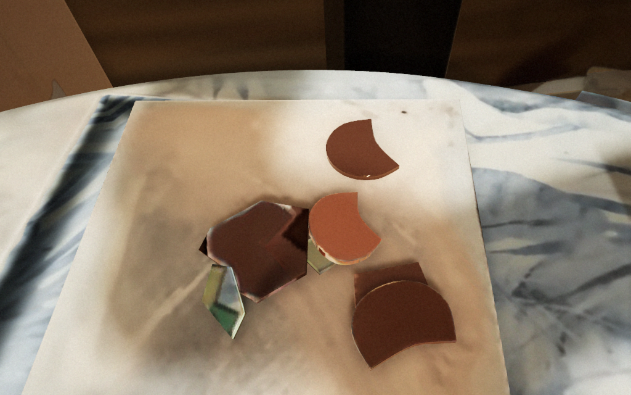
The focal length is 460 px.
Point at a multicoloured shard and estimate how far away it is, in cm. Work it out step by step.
Location: (231, 317)
Opposite edges: (211, 266), (233, 338)
Apparent size = √((233 − 211)² + (338 − 266)²) = 75 px
True size ≈ 3.9 cm
Distance = focal length × true size ÷ apparent size = 460 × 3.9 ÷ 75 = 23.9 cm
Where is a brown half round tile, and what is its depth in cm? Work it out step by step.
Location: (386, 328)
Opposite edges: (352, 335), (447, 304)
Apparent size = √((447 − 352)² + (335 − 304)²) = 100 px
True size ≈ 4.8 cm
Distance = focal length × true size ÷ apparent size = 460 × 4.8 ÷ 100 = 22.1 cm
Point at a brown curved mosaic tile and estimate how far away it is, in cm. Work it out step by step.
Location: (365, 157)
Opposite edges: (334, 168), (377, 142)
Apparent size = √((377 − 334)² + (168 − 142)²) = 50 px
True size ≈ 3.2 cm
Distance = focal length × true size ÷ apparent size = 460 × 3.2 ÷ 50 = 29.4 cm
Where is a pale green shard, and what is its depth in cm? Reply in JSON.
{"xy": [324, 266], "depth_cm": 23.6}
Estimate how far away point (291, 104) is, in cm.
31.0
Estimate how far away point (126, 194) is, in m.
0.275
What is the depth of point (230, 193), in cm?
27.1
